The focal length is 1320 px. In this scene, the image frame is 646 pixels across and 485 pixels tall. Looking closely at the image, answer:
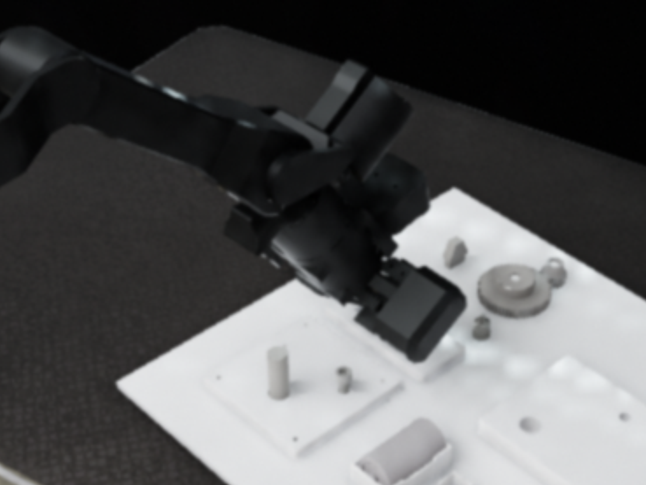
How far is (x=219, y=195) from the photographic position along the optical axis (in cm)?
124.9

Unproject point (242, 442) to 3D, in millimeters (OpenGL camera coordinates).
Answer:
(-60, -149, -992)

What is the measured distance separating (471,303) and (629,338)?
0.134m

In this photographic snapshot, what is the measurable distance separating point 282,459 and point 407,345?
0.133 metres

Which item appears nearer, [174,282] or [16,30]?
[16,30]

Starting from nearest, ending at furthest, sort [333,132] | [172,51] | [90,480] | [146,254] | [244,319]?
1. [333,132]
2. [90,480]
3. [244,319]
4. [146,254]
5. [172,51]

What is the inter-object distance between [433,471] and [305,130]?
10.55 inches

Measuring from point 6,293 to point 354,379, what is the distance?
320 millimetres

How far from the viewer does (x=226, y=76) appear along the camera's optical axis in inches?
55.84

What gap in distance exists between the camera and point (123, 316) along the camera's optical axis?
111.6 centimetres

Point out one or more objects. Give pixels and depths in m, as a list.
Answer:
- large grey round gear [499, 293]: 1.106 m
- thick grey cylinder [401, 466]: 0.932 m

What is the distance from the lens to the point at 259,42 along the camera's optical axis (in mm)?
1470

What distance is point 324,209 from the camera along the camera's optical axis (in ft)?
2.933

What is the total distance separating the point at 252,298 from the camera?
1131 mm

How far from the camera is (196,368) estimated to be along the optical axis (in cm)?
105.6

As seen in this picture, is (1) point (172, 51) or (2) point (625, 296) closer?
(2) point (625, 296)

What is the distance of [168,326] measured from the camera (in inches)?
43.51

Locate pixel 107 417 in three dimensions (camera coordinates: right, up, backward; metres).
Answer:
(-0.165, -0.134, -1.024)
